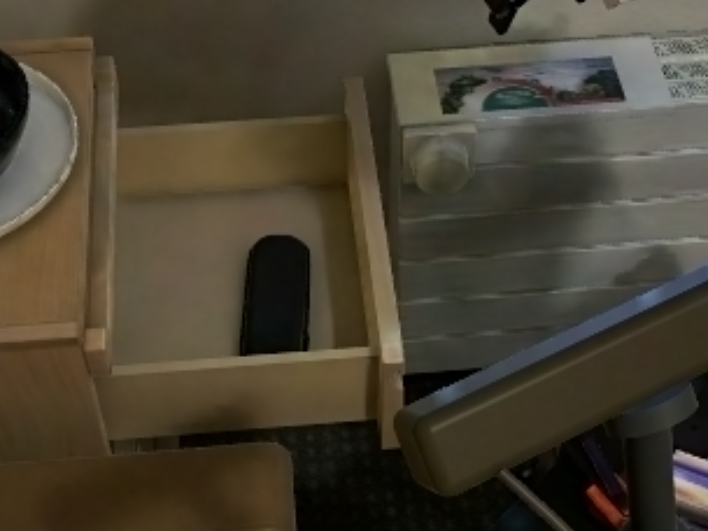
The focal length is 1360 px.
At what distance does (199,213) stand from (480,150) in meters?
0.318

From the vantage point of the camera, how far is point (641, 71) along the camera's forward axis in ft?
5.027

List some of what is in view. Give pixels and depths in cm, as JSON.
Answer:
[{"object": "thermostat knob", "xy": [434, 168], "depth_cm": 146.6}, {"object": "black glasses case", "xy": [275, 329], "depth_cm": 131.0}]

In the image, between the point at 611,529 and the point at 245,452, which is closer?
the point at 611,529

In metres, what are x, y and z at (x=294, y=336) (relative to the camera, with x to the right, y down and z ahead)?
(-0.057, 0.068, 1.305)

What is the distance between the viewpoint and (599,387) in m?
0.467

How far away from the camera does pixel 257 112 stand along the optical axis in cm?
161.4

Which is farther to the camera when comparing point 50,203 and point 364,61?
point 364,61

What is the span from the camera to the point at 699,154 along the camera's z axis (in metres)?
1.553

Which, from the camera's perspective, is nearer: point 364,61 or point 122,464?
point 122,464

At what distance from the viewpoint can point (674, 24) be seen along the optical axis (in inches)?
61.89

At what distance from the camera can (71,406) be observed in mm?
1188

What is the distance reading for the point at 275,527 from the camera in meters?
1.041

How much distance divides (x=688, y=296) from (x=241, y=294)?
3.104 ft

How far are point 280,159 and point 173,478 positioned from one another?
0.494m

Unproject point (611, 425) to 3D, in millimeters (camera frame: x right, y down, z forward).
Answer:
(91, 56, 479)

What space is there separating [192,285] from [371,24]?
368 mm

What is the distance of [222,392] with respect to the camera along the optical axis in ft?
4.087
